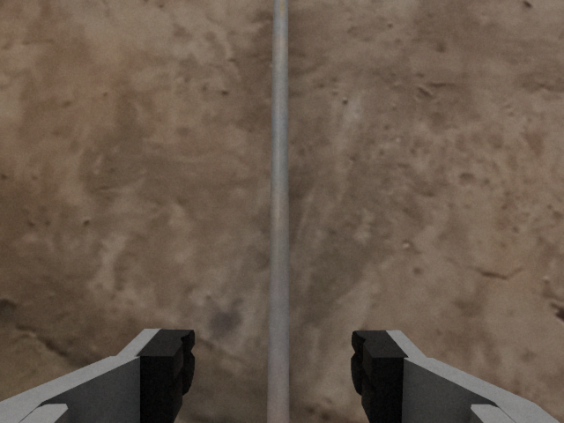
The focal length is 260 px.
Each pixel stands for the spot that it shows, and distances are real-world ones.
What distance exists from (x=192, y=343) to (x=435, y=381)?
6.7cm

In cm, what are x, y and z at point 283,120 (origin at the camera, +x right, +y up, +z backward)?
(0.1, 5.8, -16.5)

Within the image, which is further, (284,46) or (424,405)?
(284,46)

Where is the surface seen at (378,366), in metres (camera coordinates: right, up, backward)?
(0.025, -0.040, -0.067)

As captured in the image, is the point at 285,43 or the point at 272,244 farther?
the point at 285,43

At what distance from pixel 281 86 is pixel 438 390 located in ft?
0.56

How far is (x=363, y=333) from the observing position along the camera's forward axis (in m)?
0.08

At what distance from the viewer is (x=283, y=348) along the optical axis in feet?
0.44

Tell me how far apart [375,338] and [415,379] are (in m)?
0.01

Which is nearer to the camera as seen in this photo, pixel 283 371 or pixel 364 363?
pixel 364 363

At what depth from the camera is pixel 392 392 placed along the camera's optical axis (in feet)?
0.22

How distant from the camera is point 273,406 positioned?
0.13 meters

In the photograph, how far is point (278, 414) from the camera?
5.00 inches

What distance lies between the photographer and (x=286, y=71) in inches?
6.92

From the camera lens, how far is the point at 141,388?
0.215ft

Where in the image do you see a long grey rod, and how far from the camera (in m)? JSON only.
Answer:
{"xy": [281, 260], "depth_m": 0.144}

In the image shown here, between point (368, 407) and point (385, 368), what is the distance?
0.01m

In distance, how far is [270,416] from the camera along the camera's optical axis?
128 millimetres
